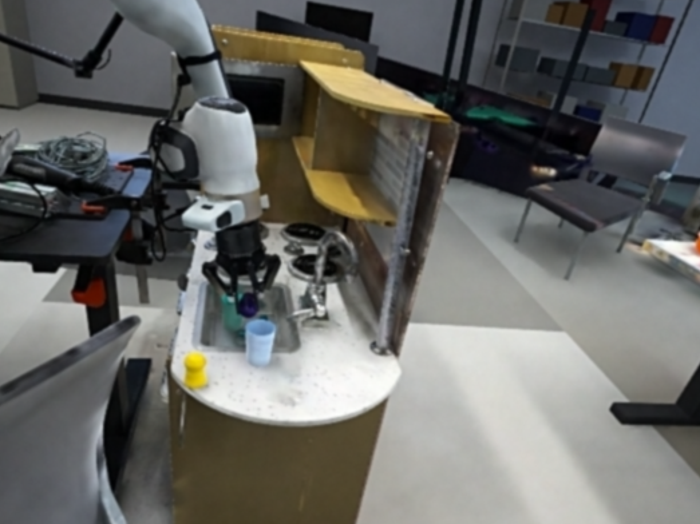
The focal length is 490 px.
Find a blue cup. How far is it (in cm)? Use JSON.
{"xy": [260, 328], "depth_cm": 81.0}
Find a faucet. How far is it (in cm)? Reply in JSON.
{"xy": [321, 258], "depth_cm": 89.8}
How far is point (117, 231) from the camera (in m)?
0.84
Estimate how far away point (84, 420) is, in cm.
43.1
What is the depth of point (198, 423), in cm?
87.9
